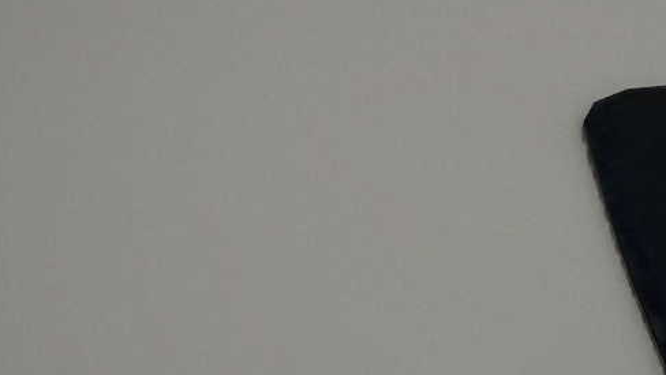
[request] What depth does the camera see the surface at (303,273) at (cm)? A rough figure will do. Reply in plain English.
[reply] The z-distance from the camera to the surface at (303,273) is 52 centimeters.
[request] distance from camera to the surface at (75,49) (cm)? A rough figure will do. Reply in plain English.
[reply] The surface at (75,49) is at a depth of 57 centimeters.
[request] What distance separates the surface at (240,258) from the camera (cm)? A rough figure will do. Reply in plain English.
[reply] Judging by eye, the surface at (240,258) is 52 centimeters from the camera.
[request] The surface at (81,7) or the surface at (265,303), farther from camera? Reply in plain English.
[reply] Checking the surface at (81,7) against the surface at (265,303), the farther from the camera turns out to be the surface at (81,7).
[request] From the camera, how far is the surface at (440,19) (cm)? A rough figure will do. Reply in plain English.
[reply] The camera sees the surface at (440,19) at a depth of 60 centimeters.
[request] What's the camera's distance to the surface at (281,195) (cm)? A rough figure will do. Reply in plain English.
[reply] The z-distance from the camera to the surface at (281,195) is 54 centimeters.
